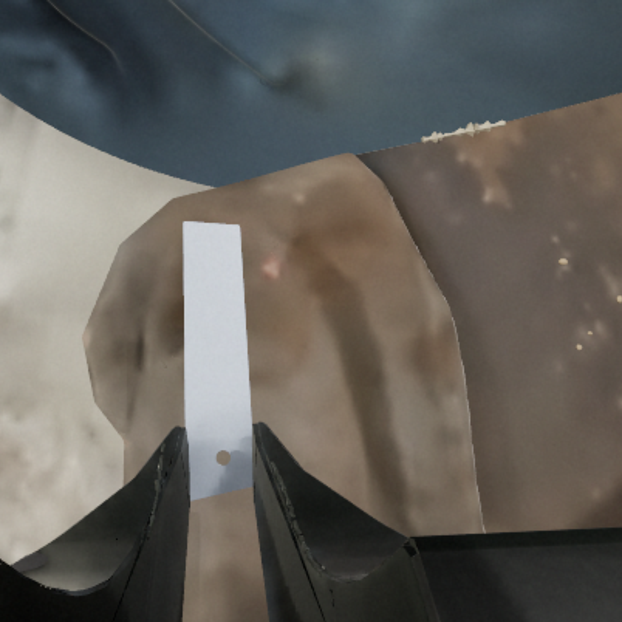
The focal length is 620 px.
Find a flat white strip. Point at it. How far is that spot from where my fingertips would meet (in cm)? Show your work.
Where the fingertips would meet: at (217, 418), depth: about 14.4 cm
Flat white strip: at (225, 321), depth: about 15.8 cm
Ahead = object depth - fingertip depth = 15.8 - 14.4 = 1.4 cm
Right of the fingertips: about 0.1 cm
Down from the fingertips: about -2.3 cm
Straight-line distance = sqrt(ahead^2 + right^2 + down^2) = sqrt(1.4^2 + 0.1^2 + (-2.3)^2) = 2.7 cm
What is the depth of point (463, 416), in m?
0.199
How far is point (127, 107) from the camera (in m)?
0.629
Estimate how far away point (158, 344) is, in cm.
20.1
